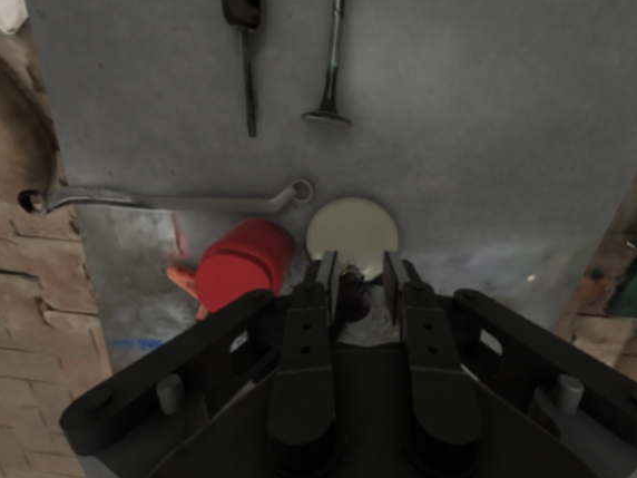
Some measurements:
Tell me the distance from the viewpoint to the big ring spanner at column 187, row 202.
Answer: The camera is 25.1 cm from the big ring spanner at column 187, row 202.
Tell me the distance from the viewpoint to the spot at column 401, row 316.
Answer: The camera is 10.4 cm from the spot at column 401, row 316.
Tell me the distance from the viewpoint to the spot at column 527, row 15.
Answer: The camera is 17.5 cm from the spot at column 527, row 15.
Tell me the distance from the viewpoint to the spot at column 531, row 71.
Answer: The camera is 18.6 cm from the spot at column 531, row 71.
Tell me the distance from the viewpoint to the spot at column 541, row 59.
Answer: The camera is 18.2 cm from the spot at column 541, row 59.
